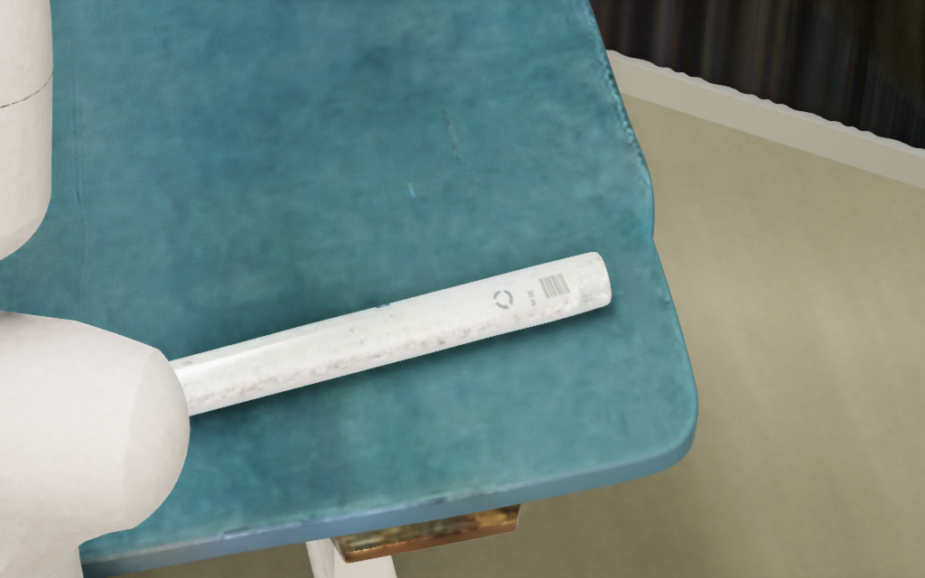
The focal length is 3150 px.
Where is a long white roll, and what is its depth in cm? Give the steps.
Location: (201, 391)
Edges: (385, 304), (399, 361)
Span in the image = √((399 − 385)² + (361 − 304)²) = 59 px
True span ≈ 3.8 cm
Distance from the camera = focal length × true span / span in the image = 3150 × 3.8 / 59 = 202.9 cm
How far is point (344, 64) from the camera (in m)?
2.20
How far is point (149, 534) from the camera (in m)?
1.98
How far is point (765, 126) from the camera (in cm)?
275.7
